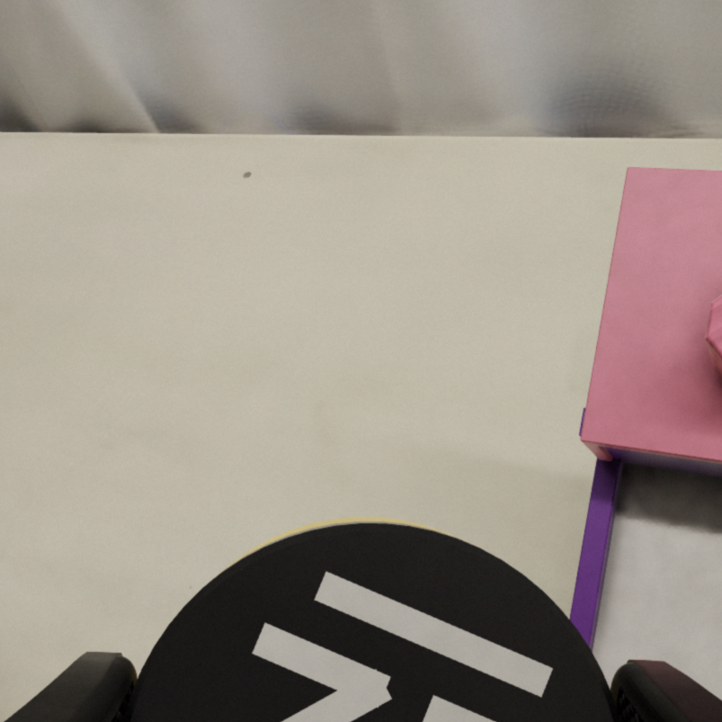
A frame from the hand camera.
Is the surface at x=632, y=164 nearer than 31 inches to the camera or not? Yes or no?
Yes
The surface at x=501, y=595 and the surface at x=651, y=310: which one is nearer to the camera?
The surface at x=501, y=595
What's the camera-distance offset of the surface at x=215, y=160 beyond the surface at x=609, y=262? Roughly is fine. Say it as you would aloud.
Four inches
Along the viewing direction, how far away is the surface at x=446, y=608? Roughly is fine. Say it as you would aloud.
Four inches
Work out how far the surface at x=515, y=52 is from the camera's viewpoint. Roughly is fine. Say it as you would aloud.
Eighteen inches
